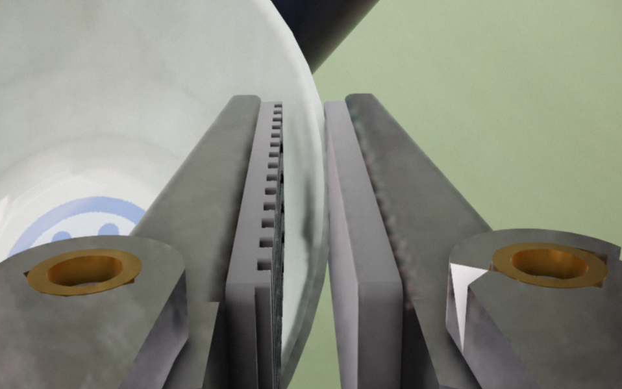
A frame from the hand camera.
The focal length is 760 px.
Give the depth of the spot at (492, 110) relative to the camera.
164.8 centimetres
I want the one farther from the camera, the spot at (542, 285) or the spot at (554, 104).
The spot at (554, 104)
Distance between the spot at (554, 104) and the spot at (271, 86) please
176.2 centimetres
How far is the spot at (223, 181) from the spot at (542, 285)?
3.8 centimetres
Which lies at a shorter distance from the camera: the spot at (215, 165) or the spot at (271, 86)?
The spot at (215, 165)
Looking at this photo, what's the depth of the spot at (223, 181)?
7.1 centimetres
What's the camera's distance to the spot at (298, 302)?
9.5 centimetres
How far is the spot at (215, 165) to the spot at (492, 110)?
163.2 centimetres
